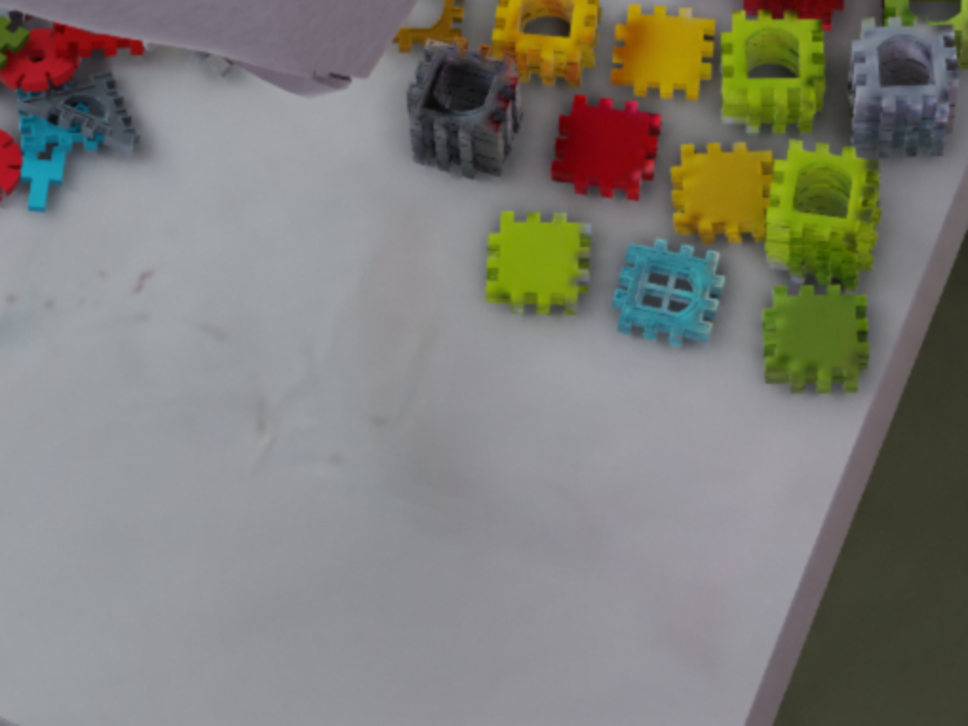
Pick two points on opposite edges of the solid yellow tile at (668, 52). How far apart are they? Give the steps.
Real size ≈ 5.1 cm
Edges: (614, 48), (712, 56)
Size in pixels = sqrt((712 - 614)^2 + (56 - 48)^2) = 98 px
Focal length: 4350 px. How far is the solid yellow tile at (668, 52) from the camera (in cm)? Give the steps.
Distance from the camera = focal length * real size / size in pixels = 4350 * 5.1 / 98 = 226.4 cm
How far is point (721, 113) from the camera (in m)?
2.23
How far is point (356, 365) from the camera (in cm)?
217.2
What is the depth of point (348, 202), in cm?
221.7
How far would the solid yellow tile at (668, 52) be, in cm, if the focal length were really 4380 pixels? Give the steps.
Distance from the camera = focal length * real size / size in pixels = 4380 * 5.1 / 98 = 227.9 cm
